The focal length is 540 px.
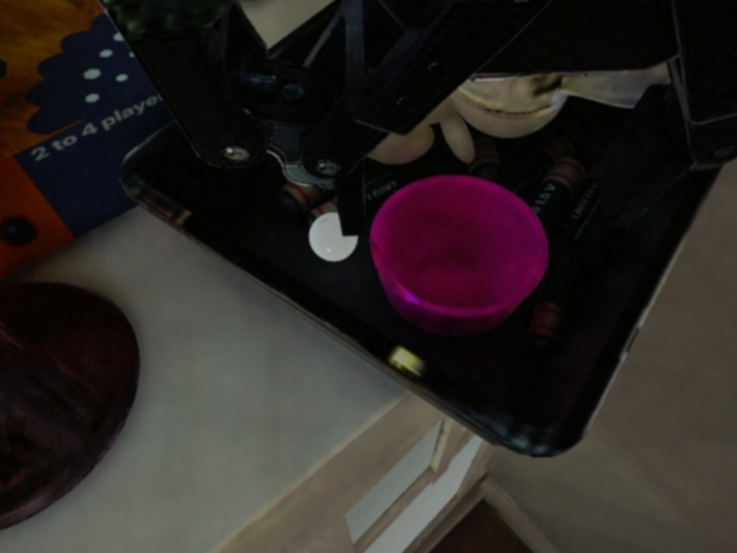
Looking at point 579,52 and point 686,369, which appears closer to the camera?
point 579,52

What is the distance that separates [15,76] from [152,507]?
17.3 centimetres

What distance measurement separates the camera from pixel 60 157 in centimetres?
20.1

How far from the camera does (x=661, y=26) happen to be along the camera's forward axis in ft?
0.276

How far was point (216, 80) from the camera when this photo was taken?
0.293ft

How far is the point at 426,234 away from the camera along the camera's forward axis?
0.702ft

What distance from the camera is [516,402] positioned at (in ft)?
0.612

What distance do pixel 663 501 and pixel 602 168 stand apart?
67.8cm

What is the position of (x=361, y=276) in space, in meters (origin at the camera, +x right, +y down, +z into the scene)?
(-0.003, 0.000, 0.216)

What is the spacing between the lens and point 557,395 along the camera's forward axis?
0.154 meters

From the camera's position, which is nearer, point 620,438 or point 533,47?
point 533,47

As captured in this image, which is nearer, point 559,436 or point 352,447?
point 559,436

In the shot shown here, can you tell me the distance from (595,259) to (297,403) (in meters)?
0.126

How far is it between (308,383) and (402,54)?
137 mm

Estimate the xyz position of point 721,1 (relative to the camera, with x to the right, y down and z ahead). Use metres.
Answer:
(0.047, -0.037, 0.072)

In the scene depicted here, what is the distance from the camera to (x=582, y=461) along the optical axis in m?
0.785

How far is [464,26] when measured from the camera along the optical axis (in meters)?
0.075
